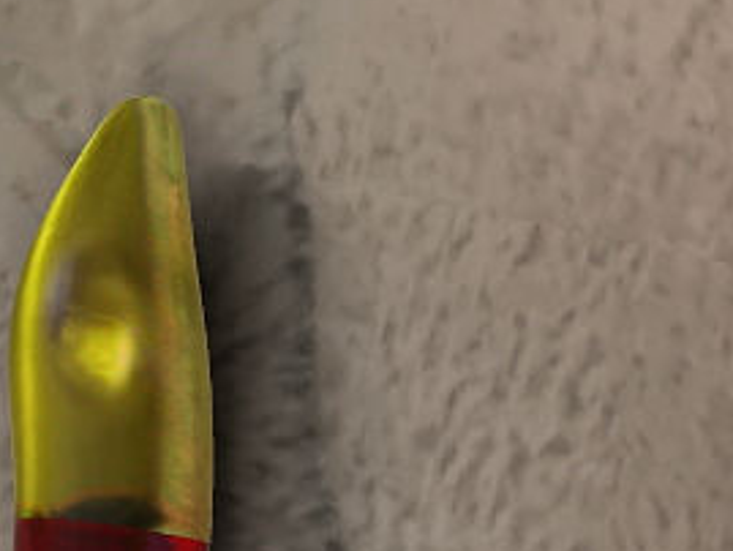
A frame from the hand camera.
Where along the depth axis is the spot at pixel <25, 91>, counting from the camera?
Somewhere near 188 mm.

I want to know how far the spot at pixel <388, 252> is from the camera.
Somewhere near 186 mm.

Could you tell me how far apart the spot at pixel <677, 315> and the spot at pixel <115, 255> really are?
Estimated: 57 mm.

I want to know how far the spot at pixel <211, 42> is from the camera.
It's about 189 mm away.

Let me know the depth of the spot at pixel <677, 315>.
About 186 mm from the camera.

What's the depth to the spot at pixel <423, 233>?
It's about 187 mm away.

